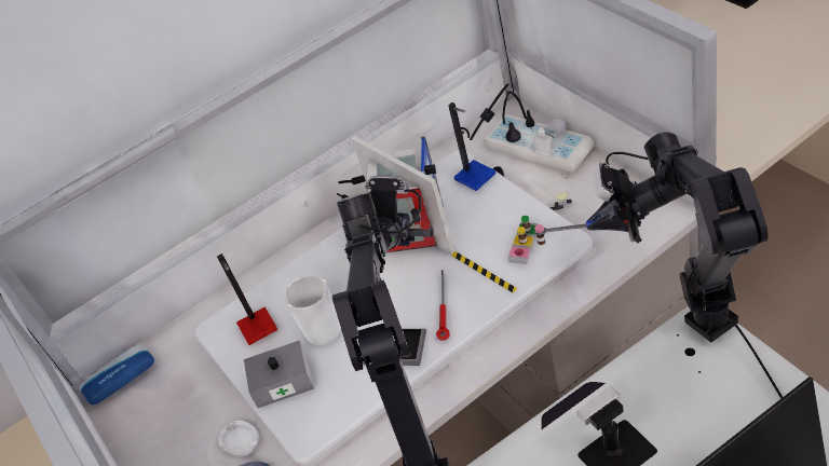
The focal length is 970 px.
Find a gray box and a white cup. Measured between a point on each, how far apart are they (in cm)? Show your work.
Gray box: pixel (277, 383), depth ≈ 179.3 cm
White cup: pixel (311, 300), depth ≈ 190.6 cm
Offset across the image ≈ 15.4 cm
Depth offset = 190.6 - 179.3 = 11.3 cm
Distance = sqrt(offset across the image^2 + depth offset^2) = sqrt(15.4^2 + 11.3^2) = 19.1 cm
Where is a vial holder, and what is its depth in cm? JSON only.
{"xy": [521, 252], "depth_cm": 195.1}
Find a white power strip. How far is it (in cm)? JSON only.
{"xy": [567, 148], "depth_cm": 218.6}
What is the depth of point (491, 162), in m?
2.253
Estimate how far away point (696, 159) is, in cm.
159.6
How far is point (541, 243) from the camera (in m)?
1.868
